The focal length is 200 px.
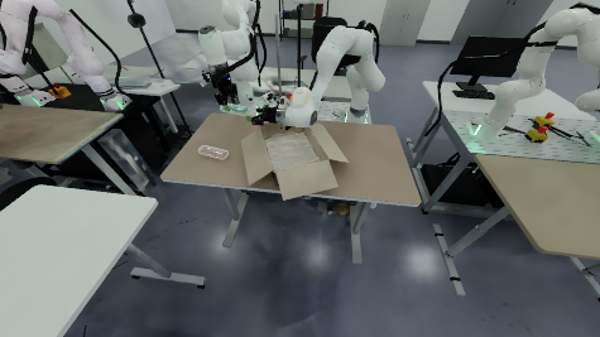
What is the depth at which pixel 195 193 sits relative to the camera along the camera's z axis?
6.584 ft

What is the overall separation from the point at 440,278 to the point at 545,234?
2.622ft

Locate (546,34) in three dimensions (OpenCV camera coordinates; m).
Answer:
(1.244, -0.678, 1.033)

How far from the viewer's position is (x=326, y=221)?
1.809 m

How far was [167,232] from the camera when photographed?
172.0cm

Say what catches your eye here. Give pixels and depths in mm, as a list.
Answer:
- brown cardboard box [294,182]: 852 mm
- pink glasses case [216,154]: 1033 mm

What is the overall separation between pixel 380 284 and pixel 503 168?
1055 mm

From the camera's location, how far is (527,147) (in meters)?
1.356

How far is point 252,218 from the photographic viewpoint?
181.9 centimetres

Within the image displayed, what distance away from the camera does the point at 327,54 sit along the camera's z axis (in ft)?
2.923

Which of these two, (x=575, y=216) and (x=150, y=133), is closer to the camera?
(x=575, y=216)

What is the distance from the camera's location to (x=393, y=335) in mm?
1269

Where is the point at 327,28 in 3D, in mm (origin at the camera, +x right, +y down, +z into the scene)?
(266, -1348, 1953)

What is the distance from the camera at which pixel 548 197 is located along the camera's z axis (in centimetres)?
102.5

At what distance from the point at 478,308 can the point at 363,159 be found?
1.339 meters

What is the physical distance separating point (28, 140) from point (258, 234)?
1603mm

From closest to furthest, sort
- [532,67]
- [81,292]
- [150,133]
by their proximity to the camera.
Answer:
1. [81,292]
2. [532,67]
3. [150,133]

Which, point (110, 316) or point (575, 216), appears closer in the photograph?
point (575, 216)
